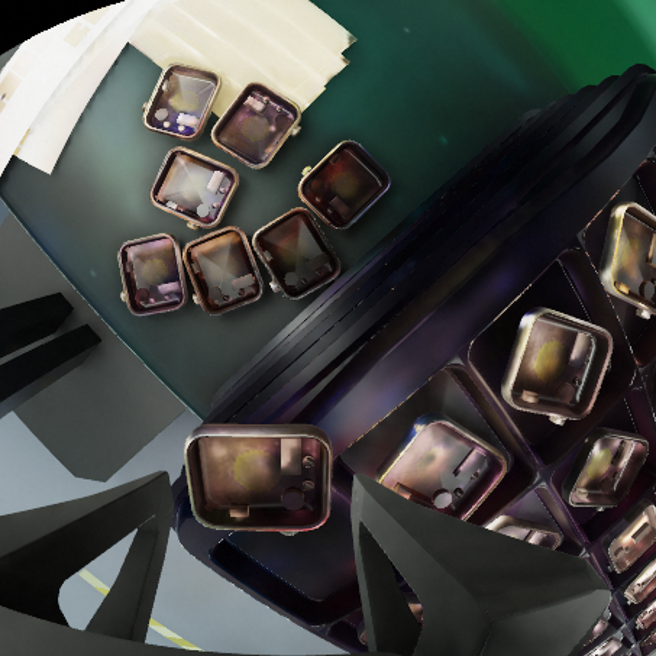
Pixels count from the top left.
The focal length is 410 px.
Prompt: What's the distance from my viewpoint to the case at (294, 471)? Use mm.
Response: 123 mm

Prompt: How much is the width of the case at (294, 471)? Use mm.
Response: 45 mm

